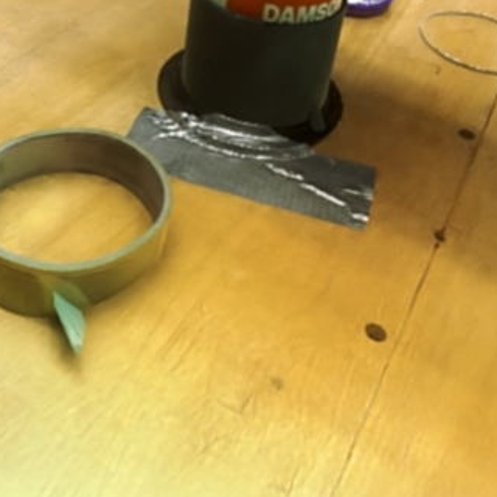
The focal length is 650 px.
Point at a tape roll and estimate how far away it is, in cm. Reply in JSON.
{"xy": [45, 288], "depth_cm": 23.6}
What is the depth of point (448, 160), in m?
0.352
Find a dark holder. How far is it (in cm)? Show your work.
Location: (261, 81)
Endpoints: (186, 33), (332, 69)
Span in the image = √((332 − 186)² + (69 − 33)²) = 150 px
Real span ≈ 7.7 cm
Distance = focal length × real span ÷ span in the image = 650 × 7.7 ÷ 150 = 33.4 cm
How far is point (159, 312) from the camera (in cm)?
25.7
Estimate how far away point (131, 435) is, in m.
0.219
